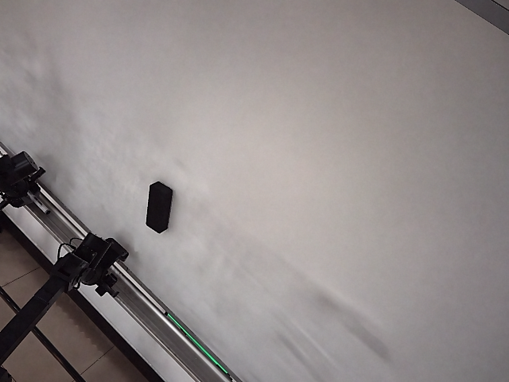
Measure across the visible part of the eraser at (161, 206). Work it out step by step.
Actual size ≈ 5.5 cm
Edges: (148, 205), (170, 208)
Size in the image = sqrt((170 - 148)^2 + (208 - 205)^2) = 22 px
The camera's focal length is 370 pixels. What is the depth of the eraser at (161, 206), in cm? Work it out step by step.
Depth = focal length * actual size / size in the image = 370 * 5.5 / 22 = 92.5 cm
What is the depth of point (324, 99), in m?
0.602
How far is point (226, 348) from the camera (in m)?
0.988
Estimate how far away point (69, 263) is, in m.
0.804
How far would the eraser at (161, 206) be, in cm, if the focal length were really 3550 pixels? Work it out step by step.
Depth = focal length * actual size / size in the image = 3550 * 5.5 / 22 = 887.5 cm
